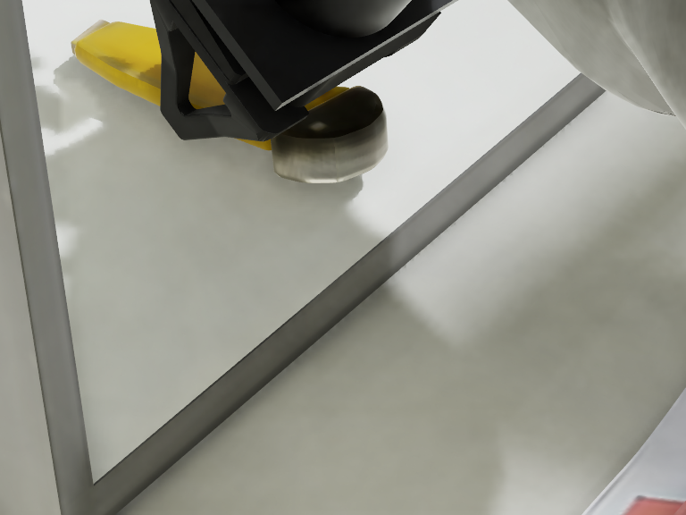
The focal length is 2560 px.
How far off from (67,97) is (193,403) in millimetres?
198

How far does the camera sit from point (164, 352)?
0.839 metres

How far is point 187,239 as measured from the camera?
89.2 cm

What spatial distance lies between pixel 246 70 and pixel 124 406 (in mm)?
115

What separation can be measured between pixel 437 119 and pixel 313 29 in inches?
4.76

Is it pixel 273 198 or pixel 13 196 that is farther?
pixel 273 198

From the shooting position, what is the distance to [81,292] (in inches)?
34.22

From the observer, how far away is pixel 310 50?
32.75 inches

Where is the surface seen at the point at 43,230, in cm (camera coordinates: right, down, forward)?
(-8.5, -0.8, 72.5)

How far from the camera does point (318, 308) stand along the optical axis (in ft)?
2.829

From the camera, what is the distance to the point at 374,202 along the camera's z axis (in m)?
0.904

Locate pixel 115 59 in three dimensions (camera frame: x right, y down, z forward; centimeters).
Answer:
(-8.4, -7.3, 94.8)

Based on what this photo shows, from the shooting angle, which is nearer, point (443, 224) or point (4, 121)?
point (4, 121)

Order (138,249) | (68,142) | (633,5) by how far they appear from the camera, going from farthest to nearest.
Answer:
(68,142), (138,249), (633,5)

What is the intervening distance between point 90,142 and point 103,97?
32 millimetres

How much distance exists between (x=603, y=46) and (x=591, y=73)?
33 millimetres

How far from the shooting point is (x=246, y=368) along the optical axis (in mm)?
837

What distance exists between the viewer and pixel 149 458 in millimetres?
807

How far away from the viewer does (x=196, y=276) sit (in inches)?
34.37

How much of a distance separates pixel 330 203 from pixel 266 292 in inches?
2.21

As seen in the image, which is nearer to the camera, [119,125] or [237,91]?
[237,91]

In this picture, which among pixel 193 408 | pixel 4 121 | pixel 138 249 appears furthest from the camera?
pixel 138 249

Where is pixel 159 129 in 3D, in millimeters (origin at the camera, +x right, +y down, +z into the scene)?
(-68, -48, 951)
